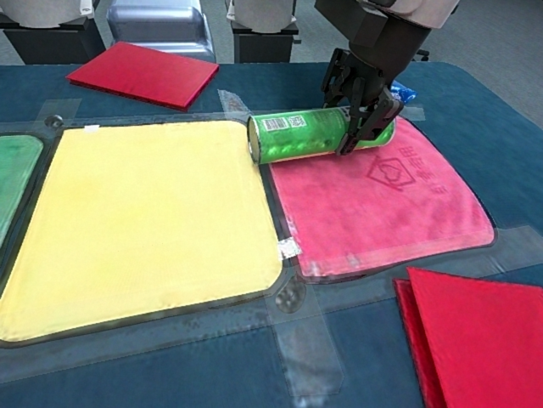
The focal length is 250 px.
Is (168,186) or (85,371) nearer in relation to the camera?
(85,371)

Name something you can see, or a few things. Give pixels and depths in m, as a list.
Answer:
- red notebook (131, 70): 0.473 m
- green chip can (293, 127): 0.334 m
- mat (167, 211): 0.314 m

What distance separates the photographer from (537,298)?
28.3 cm

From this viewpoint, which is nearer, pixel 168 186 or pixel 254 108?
pixel 168 186

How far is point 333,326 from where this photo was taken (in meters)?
0.259

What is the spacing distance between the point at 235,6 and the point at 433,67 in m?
0.511

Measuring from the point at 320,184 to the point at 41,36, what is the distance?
2.272ft

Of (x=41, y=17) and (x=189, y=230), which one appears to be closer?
(x=189, y=230)

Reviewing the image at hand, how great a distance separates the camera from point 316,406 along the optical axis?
220mm

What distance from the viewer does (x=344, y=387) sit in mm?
230

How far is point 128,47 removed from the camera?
0.521 metres

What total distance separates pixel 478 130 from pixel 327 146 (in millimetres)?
349

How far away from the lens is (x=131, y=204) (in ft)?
1.032

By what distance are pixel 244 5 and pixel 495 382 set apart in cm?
78.8

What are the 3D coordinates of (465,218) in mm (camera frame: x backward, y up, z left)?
(-351, -21, -268)

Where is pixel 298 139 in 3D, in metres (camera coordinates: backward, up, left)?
(-0.338, 0.085, -0.036)

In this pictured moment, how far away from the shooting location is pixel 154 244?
0.942 ft

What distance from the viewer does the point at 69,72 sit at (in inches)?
18.45
